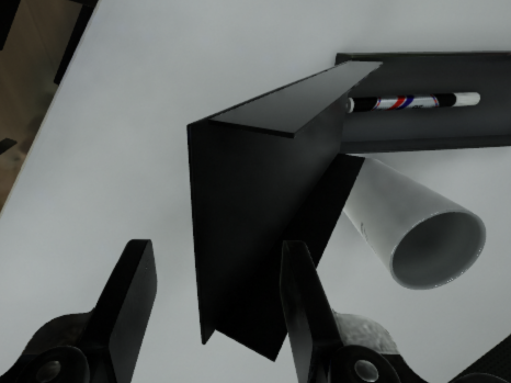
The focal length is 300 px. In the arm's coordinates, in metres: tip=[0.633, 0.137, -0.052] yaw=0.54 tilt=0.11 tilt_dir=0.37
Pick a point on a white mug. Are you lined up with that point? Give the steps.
White mug: at (435, 226)
Where the gripper would land: (216, 247)
Gap right in the picture: about 0.227 m
Gap up in the picture: about -0.104 m, after correcting for the viewing angle (in raw pixels, the point is above the landing spot)
Picture right, in the arm's axes = (cos(yaw), sin(yaw)) = (cos(0.54), sin(0.54)) = (0.858, 0.514)
Picture up, in the arm's axes = (-sin(yaw), cos(yaw)) = (-0.514, 0.858)
Move = gap right * picture right + gap up * picture up = 0.227 * (0.858, 0.514) + (-0.104) * (-0.514, 0.858) = (0.248, 0.027) m
Goal = tip + move = (0.633, 0.137) + (0.248, 0.027) = (0.881, 0.164) m
Length of the move = sqrt(0.248^2 + 0.027^2) = 0.249 m
Lined up (within 0.02 m)? 0.249 >= 0.02, so no
